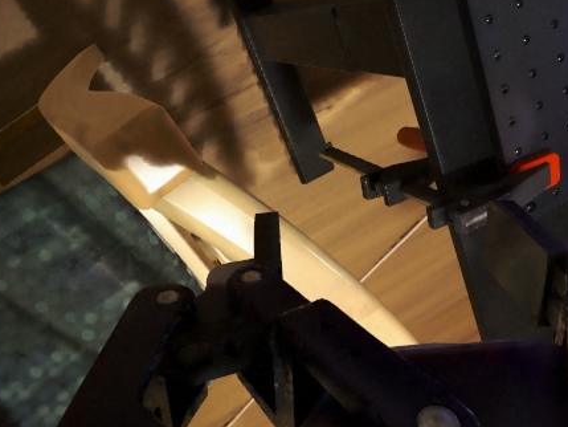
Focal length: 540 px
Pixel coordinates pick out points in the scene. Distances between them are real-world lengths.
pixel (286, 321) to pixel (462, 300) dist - 57.7 inches.
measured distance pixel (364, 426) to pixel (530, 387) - 1.2 inches.
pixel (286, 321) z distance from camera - 3.8 inches.
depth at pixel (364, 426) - 3.1 inches.
